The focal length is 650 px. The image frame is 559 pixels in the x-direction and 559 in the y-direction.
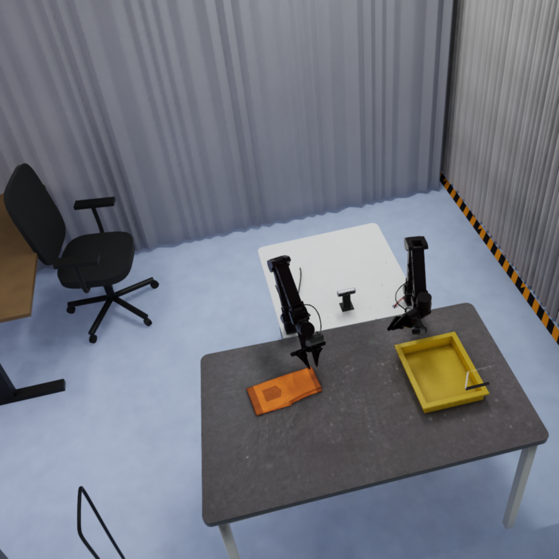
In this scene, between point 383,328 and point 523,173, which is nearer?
point 383,328

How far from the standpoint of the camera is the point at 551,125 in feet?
11.46

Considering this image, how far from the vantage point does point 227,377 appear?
291.6 centimetres

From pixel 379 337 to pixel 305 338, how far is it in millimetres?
444

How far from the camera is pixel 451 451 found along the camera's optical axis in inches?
99.55

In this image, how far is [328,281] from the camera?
130.08 inches

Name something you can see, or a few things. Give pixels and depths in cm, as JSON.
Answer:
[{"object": "tub", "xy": [439, 368], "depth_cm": 282.8}, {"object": "orange garment", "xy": [274, 399], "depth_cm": 278.8}]

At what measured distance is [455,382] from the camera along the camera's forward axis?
2763 millimetres

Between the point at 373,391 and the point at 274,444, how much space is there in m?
0.48

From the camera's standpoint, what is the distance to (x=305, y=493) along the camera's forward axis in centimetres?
246.2

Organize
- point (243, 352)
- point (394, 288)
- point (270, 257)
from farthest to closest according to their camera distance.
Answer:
1. point (270, 257)
2. point (394, 288)
3. point (243, 352)

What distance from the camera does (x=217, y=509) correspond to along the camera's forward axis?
8.040 ft

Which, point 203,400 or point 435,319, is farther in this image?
point 435,319

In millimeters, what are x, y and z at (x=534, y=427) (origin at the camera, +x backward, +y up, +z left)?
(-2570, -587, -1014)

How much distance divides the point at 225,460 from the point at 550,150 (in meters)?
2.42

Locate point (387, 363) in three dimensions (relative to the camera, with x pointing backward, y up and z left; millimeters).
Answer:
(-2883, -375, -482)

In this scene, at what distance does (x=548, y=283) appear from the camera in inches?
152.97

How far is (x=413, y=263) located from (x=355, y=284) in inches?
19.77
